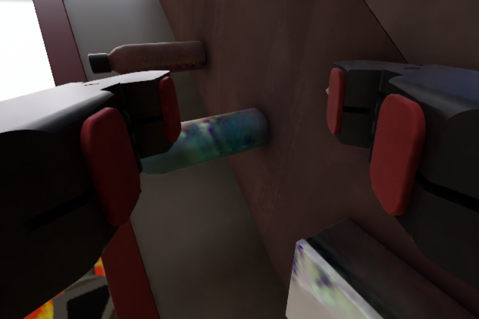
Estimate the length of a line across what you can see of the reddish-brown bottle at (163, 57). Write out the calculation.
True size ~ 14.8 cm
Edges: (89, 61), (206, 55)
Size in pixels = sqrt((206 - 89)**2 + (61 - 55)**2) = 117 px
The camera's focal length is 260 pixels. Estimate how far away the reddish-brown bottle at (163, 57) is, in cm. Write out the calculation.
Depth = focal length * true size / size in pixels = 260 * 14.8 / 117 = 32.9 cm
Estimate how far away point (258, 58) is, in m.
0.268
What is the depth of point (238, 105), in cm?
33.5
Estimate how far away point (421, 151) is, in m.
0.065
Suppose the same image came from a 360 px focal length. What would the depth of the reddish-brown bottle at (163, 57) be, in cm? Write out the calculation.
Depth = focal length * true size / size in pixels = 360 * 14.8 / 117 = 45.5 cm
